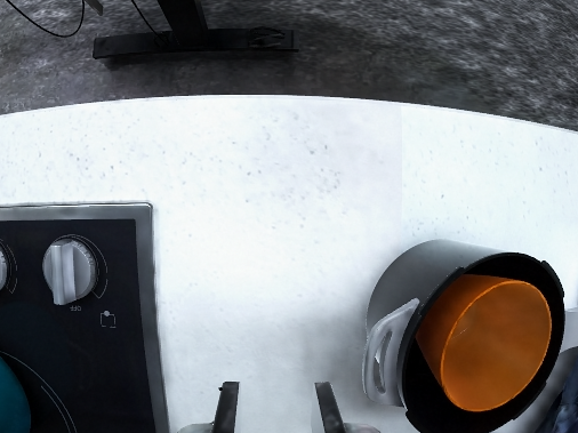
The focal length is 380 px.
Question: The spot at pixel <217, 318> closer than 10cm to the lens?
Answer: No.

